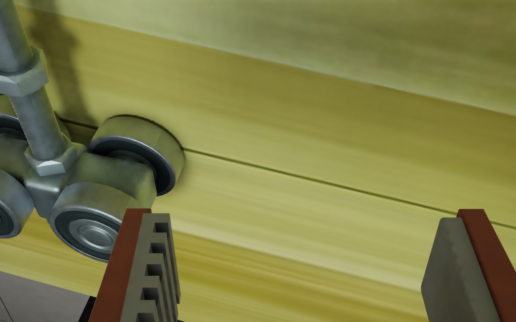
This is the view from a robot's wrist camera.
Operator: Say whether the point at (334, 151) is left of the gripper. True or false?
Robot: False
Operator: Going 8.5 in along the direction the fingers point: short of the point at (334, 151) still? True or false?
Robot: False
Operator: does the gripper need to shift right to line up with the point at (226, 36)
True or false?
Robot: False
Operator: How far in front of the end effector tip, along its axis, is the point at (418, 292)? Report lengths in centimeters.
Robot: 9.4 cm from the fingertips.
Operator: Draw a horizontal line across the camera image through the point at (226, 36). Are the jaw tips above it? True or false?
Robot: False.
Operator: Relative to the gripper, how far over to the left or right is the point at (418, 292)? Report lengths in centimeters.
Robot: 6.3 cm to the right, roughly.
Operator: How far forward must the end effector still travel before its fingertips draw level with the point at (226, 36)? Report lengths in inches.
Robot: Close to 3.6 in.
